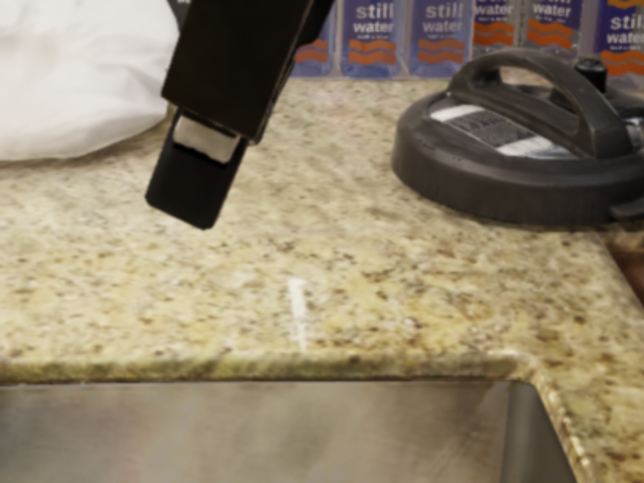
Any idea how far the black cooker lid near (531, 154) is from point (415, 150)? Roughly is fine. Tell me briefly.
~9 cm
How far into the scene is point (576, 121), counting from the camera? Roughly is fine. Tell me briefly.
Close to 117 cm.
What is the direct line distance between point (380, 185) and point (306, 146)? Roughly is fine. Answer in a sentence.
The distance is about 10 cm.
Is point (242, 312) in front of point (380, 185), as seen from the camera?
yes
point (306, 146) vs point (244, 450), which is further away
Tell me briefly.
Looks like point (306, 146).
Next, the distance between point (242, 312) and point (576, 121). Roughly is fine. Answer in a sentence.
It's about 34 cm.
